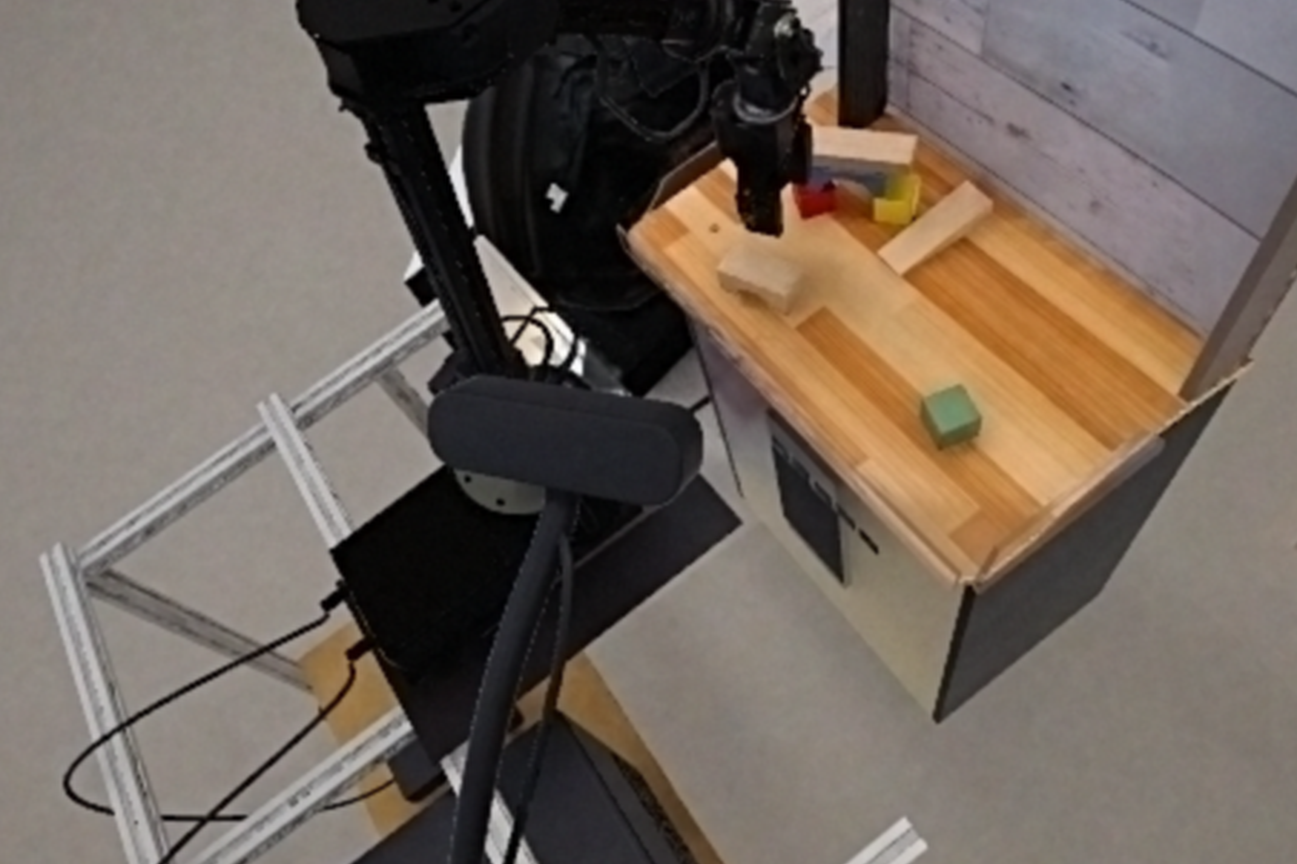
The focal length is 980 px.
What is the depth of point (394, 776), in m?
1.00
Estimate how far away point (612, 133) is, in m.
0.97
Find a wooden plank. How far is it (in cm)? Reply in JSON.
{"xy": [882, 150], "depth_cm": 74.2}
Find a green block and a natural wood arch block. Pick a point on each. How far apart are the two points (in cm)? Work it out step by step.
Green block: at (945, 429), depth ≈ 66.4 cm
Natural wood arch block: at (787, 276), depth ≈ 75.8 cm
Difference in the image plane ≈ 13.7 cm
Depth difference = 75.8 - 66.4 = 9.4 cm
Distance = √(difference in the image plane² + depth difference²) = √(13.7² + 9.4²) = 16.6 cm
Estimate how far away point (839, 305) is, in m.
0.77
